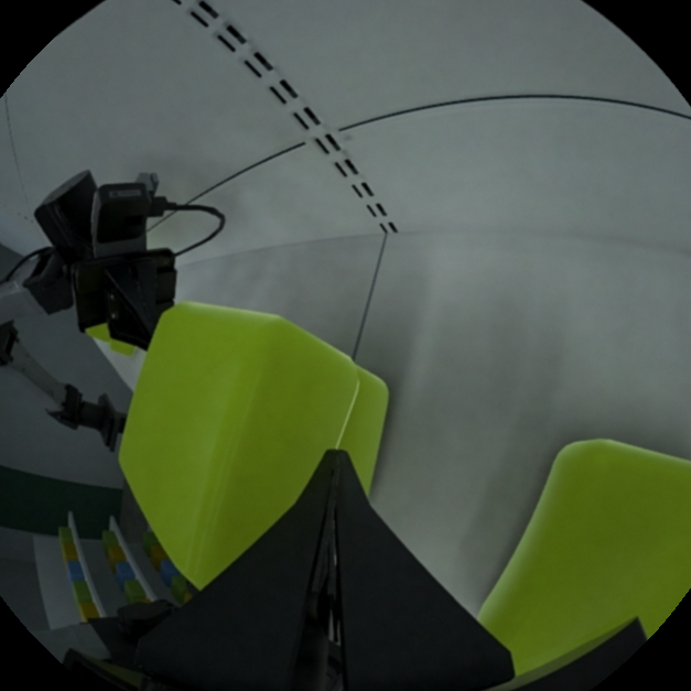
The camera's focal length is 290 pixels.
[request] What is the Euclidean distance between the spot at pixel [527, 570] and the spot at pixel [121, 281] (millimeters)? Say it as you would aloud.
[reply] Three hundred millimetres
[request] If I'm looking through this camera, how far away is the spot at pixel [311, 420] (millimeters)? Say it as you would aloud.
[reply] One hundred nine millimetres
[request] In terms of distance to the camera, which is greater: the spot at pixel [121, 281] or the spot at pixel [237, 352]?
[reply] The spot at pixel [121, 281]
[request] Depth to the spot at pixel [527, 570], please. Measure in millimeters. Say it as you would aloud.
[reply] Seventy-nine millimetres
[request] Roughly how far is the spot at pixel [587, 467] from the spot at pixel [237, 352] in the actual scene (millimeters)? Say it as you would aloud.
[reply] One hundred forty-one millimetres
[request] What's the camera's distance to the spot at pixel [202, 576] (millimeters)? Say it as you would aloud.
[reply] Seventy-nine millimetres
[request] What is the distance between the camera and the spot at pixel [587, 467] (millimeters)? Say it as you would aloud.
[reply] Seventy-nine millimetres
